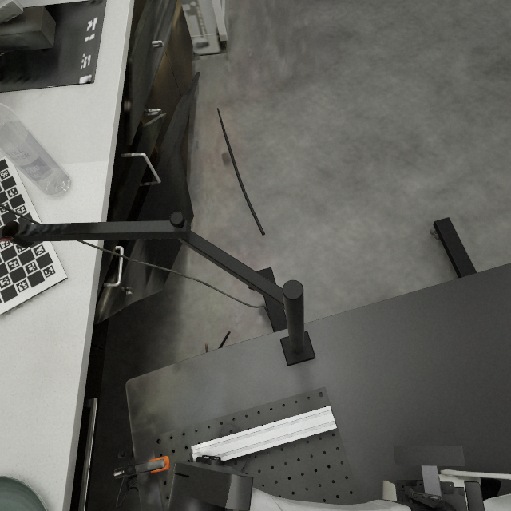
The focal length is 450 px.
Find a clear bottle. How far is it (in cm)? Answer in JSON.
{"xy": [28, 160], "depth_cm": 90.5}
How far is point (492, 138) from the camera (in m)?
1.978
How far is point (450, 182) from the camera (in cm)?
191.6
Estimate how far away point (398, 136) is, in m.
2.035
